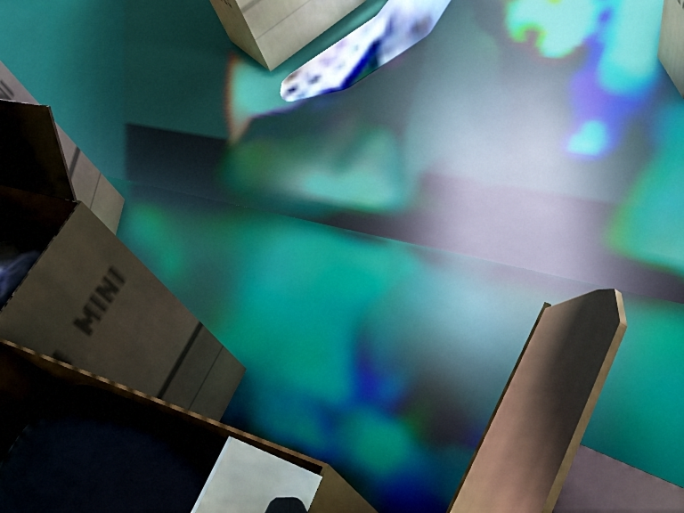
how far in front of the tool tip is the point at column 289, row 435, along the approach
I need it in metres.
0.331 metres more.
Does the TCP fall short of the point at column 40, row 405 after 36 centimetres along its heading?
Nope
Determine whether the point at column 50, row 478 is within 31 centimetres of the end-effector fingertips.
Yep
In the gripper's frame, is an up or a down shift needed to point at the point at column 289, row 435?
For pointing at the point at column 289, row 435, the required vertical shift in the gripper frame is down.
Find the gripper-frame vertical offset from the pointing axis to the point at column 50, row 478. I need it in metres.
You'd move 0.117 metres down.
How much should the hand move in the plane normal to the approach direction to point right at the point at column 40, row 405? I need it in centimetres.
It's 14.1 centimetres to the left and 13.6 centimetres down.
